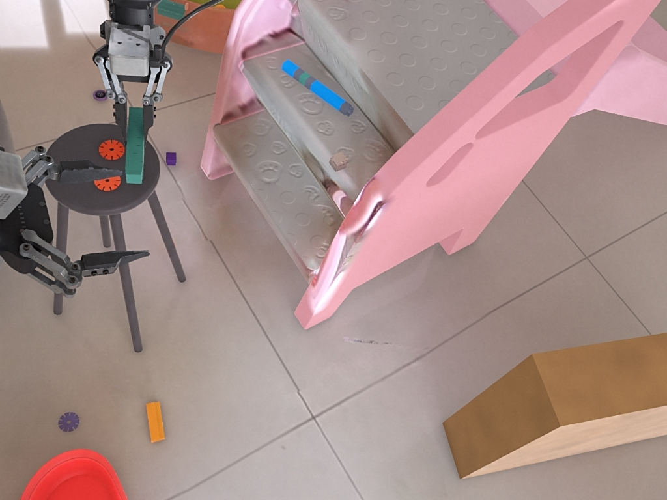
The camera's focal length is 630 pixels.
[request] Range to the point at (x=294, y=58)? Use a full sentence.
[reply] From where the picture was taken, the point at (x=294, y=58) is about 1145 mm away.
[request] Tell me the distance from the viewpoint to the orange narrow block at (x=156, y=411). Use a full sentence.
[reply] From the lens, the orange narrow block at (x=156, y=411) is about 1094 mm away.
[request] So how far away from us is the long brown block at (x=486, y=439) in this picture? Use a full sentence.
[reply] The camera is separated from the long brown block at (x=486, y=439) by 1052 mm.
